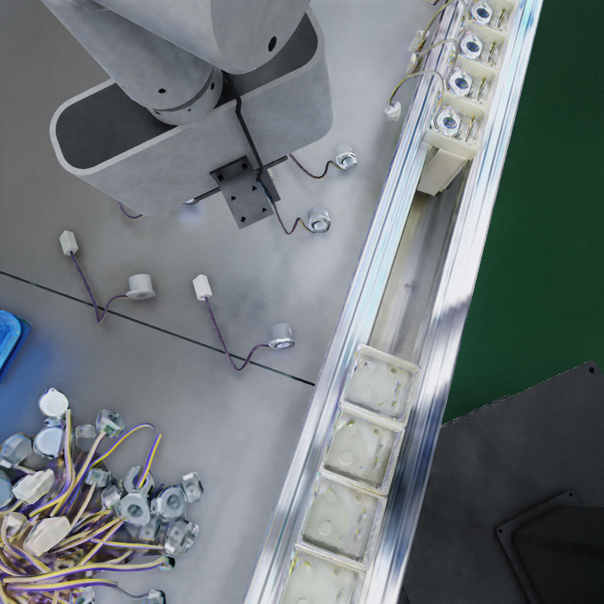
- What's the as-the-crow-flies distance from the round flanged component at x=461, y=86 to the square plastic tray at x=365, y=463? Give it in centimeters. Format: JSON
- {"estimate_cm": 37.2}
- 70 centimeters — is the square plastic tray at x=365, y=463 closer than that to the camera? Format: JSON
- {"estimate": true}
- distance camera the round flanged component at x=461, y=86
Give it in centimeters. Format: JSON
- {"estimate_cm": 50.7}
